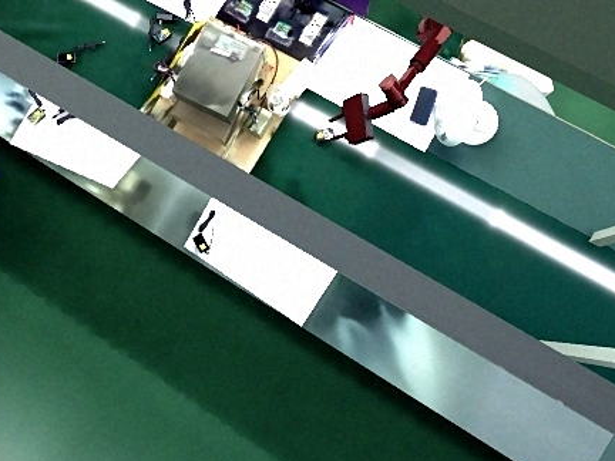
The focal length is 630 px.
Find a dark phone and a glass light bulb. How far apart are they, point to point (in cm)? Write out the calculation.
Dark phone: at (427, 104), depth: about 235.6 cm
Glass light bulb: at (281, 101), depth: about 221.2 cm
Offset in the image plane: about 55.6 cm
Depth offset = 235.6 - 221.2 = 14.4 cm
Total distance = sqrt(offset in the image plane^2 + depth offset^2) = sqrt(55.6^2 + 14.4^2) = 57.4 cm
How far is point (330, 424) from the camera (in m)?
3.070
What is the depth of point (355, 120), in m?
2.224
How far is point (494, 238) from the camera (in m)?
2.291
